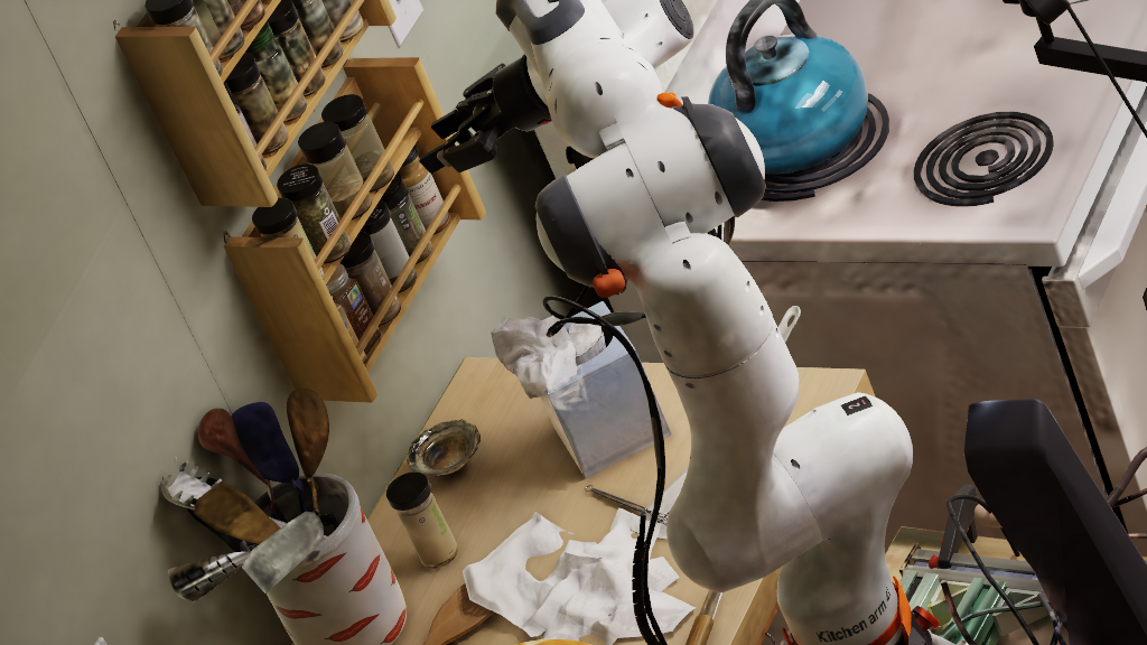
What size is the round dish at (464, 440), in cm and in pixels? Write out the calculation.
Real size ≈ 9.0 cm
Edges: (409, 466), (478, 431)
Apparent size = √((478 - 409)² + (466 - 431)²) = 77 px
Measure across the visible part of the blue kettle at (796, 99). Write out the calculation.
Real size ≈ 20.7 cm
Edges: (733, 22), (839, 151)
Apparent size = √((839 - 733)² + (151 - 22)²) = 167 px
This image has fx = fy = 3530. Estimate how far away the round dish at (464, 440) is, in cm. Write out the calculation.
Distance = focal length · real size / apparent size = 3530 · 9.0 / 77 = 412.6 cm
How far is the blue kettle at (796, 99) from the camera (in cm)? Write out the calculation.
Distance = focal length · real size / apparent size = 3530 · 20.7 / 167 = 437.6 cm
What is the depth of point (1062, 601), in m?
3.489
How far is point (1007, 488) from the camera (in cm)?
339.0
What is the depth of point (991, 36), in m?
4.395
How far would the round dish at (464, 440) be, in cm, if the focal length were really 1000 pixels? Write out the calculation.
Distance = focal length · real size / apparent size = 1000 · 9.0 / 77 = 116.9 cm
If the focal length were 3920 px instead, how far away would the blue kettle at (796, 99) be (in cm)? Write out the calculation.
Distance = focal length · real size / apparent size = 3920 · 20.7 / 167 = 485.9 cm
